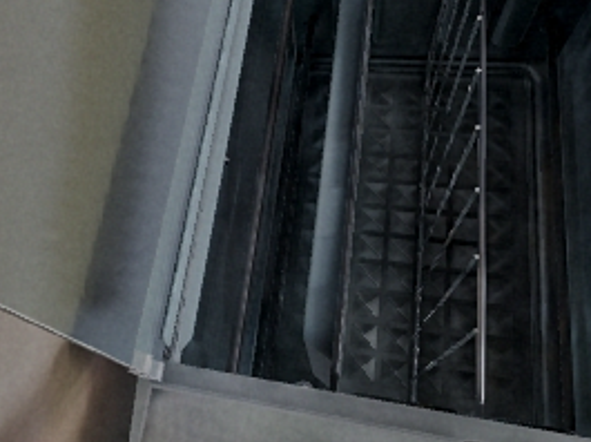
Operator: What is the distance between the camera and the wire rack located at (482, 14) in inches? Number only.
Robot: 12.0
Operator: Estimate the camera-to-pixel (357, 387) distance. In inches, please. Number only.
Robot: 18.2
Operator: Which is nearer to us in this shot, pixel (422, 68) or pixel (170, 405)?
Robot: pixel (170, 405)
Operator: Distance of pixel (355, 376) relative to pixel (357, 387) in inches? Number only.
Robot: 0.3
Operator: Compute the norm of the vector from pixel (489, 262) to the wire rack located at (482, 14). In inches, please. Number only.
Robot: 9.3
